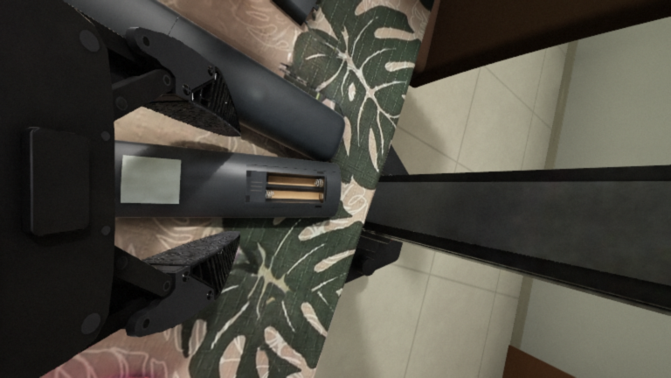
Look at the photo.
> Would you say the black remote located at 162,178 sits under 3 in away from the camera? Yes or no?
No
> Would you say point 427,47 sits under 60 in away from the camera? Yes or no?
Yes
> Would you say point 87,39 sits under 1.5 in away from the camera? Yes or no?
No
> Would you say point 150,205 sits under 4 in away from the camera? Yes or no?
No
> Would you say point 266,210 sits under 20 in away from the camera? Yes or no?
Yes
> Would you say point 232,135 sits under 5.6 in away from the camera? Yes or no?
No
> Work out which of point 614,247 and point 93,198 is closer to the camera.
Point 93,198
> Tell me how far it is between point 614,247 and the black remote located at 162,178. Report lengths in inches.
Approximately 16.9 in
